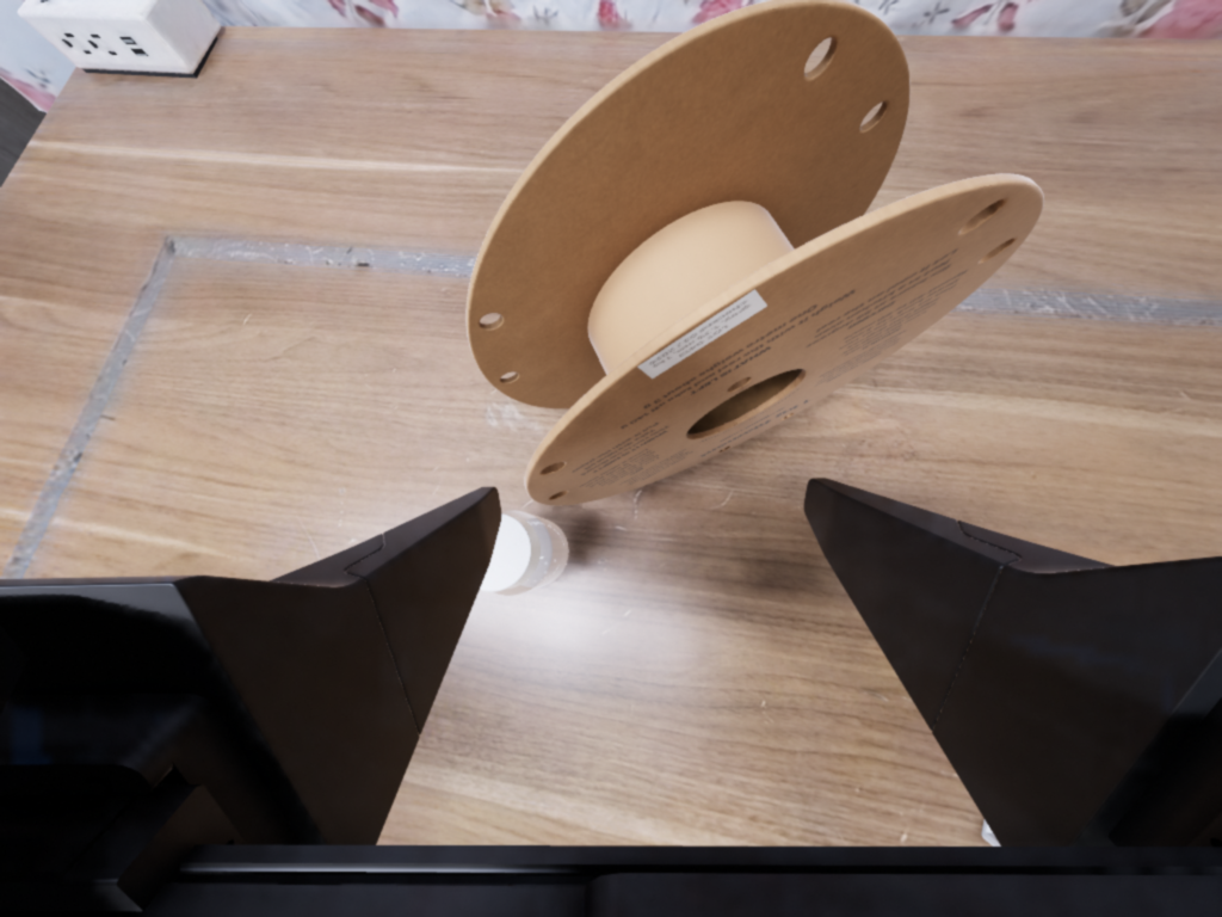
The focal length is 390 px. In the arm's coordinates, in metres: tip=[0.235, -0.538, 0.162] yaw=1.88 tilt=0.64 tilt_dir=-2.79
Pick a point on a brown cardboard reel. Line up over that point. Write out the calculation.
Brown cardboard reel: pixel (715, 186)
Where the gripper would land: (644, 530)
Error right in the picture ≈ 0.027 m
Error up in the picture ≈ 0.107 m
Picture right, in the arm's axes = (cos(yaw), sin(yaw)) = (cos(1.88), sin(1.88)) = (-0.304, 0.953)
Picture up, in the arm's axes = (-sin(yaw), cos(yaw)) = (-0.953, -0.304)
Move = error right × picture right + error up × picture up = 0.027 × (-0.304, 0.953) + 0.107 × (-0.953, -0.304) = (-0.110, -0.007) m
Target = tip + move = (0.235, -0.538) + (-0.110, -0.007) = (0.125, -0.545) m
Length of the move = √((-0.110)² + (-0.007)²) = 0.110 m
Lined up before moving (within 0.02 m)? 0.110 ≥ 0.02, so no
